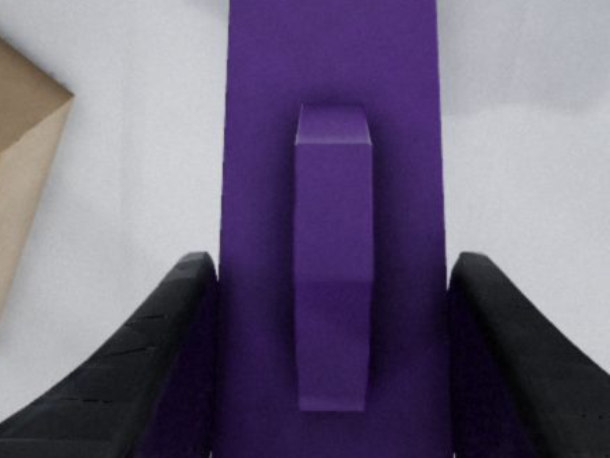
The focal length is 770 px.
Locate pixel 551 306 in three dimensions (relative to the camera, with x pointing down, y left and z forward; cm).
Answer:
(1.9, -5.9, 18.5)

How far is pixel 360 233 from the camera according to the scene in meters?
0.097

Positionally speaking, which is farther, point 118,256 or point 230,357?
point 118,256

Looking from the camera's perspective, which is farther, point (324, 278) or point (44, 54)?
point (44, 54)

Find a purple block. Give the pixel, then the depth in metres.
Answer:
[316, 382], 0.108 metres

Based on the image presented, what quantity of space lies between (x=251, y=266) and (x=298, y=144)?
0.026m

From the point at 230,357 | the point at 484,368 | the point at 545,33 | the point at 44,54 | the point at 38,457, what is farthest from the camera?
the point at 44,54

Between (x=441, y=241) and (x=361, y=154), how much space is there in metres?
0.026

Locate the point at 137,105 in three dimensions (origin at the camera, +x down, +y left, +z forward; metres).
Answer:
(-0.033, 0.045, 0.206)

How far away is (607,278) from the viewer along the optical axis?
0.172m

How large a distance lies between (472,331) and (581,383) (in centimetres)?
1.9

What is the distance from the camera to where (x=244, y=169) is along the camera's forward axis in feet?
0.401

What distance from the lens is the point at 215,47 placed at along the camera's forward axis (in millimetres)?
181

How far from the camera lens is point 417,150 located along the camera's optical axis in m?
0.122

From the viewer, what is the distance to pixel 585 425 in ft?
0.246

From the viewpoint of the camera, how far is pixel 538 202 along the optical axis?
0.167m

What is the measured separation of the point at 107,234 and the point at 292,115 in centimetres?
14.4

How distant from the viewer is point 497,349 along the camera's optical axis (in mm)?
90
